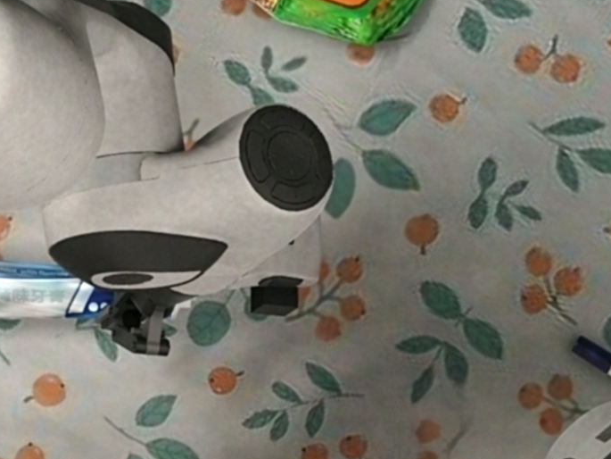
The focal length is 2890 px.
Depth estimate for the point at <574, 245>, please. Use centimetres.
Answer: 215
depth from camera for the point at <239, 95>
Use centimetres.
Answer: 217
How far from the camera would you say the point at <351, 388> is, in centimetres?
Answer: 211
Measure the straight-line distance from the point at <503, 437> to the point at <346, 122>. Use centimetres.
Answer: 26
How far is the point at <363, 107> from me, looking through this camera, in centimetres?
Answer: 218
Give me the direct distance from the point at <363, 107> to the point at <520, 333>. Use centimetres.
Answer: 21
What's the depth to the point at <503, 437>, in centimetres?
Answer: 211
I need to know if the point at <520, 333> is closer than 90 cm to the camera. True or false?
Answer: False
